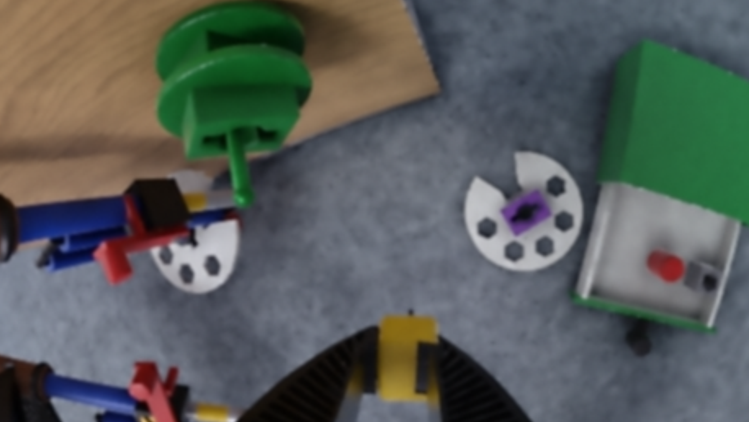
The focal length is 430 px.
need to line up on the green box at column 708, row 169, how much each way Right: 0.127 m, up: 0.041 m.
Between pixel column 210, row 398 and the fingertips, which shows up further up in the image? The fingertips.
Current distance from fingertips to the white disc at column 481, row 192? Around 0.126 m.
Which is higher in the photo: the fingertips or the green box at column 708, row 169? The green box at column 708, row 169.
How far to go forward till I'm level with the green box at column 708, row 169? Around 0.076 m.
